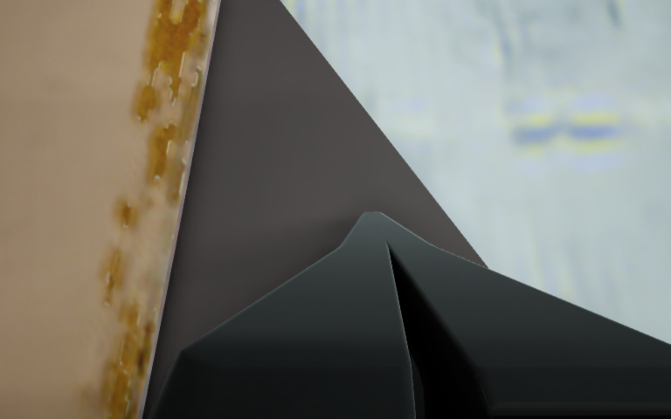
<question>Which one's further back, the point at (68, 384) or the point at (418, 43)?</question>
<answer>The point at (418, 43).</answer>
<question>How far is the point at (119, 343) from me, looking through this camera?</question>
<answer>It's roughly 4 in from the lens.</answer>
<question>In this picture, how far from the camera is the point at (436, 65)?</question>
<answer>I'd say 6 in.</answer>
<question>How far from the camera would you say the point at (625, 225) is?</question>
<answer>Somewhere near 5 in.</answer>
<question>Tell me the distance from the camera to the point at (529, 203).</question>
<answer>Its depth is about 5 in.</answer>
<question>Report the point-to-point distance between the point at (436, 65) and the point at (529, 203).</question>
<answer>About 2 in, straight-line.</answer>
<question>what is distance between the point at (126, 78) and the point at (68, 384)</question>
<answer>The distance is about 3 in.</answer>
